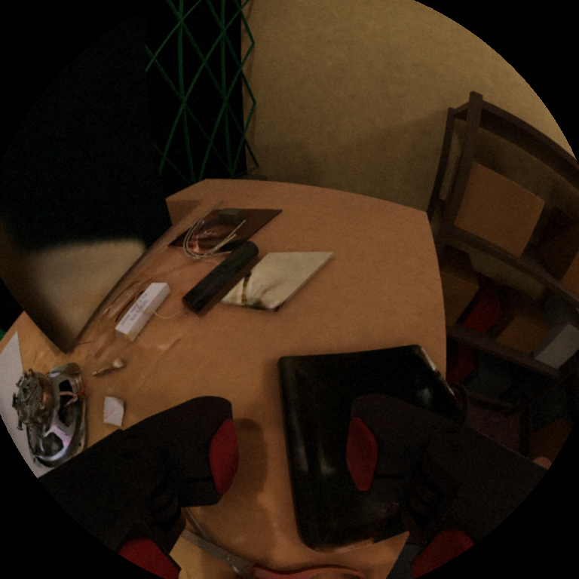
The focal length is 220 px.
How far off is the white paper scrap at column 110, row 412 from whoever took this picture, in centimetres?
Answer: 12.0 centimetres.
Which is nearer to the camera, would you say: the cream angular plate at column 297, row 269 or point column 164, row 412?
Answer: Point column 164, row 412.
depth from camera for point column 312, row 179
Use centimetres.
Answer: 98.9 centimetres.
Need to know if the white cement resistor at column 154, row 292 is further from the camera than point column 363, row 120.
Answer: No.
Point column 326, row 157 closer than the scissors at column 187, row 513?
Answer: No.
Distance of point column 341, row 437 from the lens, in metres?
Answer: 0.123 metres.
